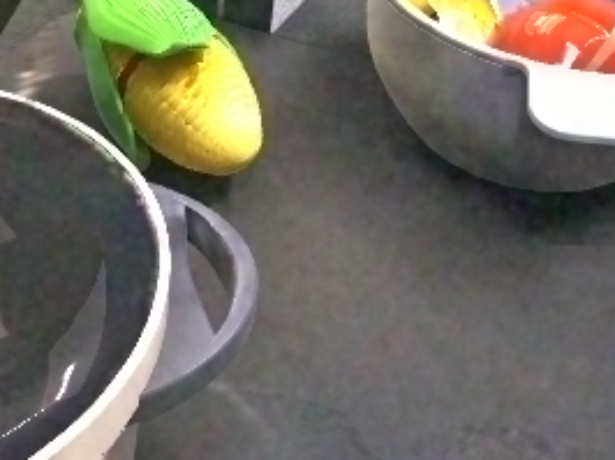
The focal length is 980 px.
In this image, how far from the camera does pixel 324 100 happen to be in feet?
1.092

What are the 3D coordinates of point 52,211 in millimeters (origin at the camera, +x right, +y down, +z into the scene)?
(-45, -3, 171)

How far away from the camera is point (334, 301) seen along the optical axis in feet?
0.848

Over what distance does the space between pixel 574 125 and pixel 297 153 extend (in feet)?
0.308

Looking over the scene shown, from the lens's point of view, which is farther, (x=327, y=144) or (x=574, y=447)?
(x=327, y=144)

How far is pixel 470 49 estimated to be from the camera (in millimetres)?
261

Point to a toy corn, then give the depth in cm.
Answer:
(142, 3), 27.5 cm

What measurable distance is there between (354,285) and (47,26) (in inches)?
6.47

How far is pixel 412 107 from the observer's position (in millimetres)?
292

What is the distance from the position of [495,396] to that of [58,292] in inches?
4.83

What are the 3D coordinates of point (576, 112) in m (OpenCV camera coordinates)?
(0.067, -0.030, 0.246)

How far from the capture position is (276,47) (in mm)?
357

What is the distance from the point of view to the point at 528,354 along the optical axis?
253mm

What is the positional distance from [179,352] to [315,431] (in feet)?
0.215

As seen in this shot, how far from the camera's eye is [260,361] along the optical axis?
0.239 m

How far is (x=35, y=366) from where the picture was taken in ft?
0.479
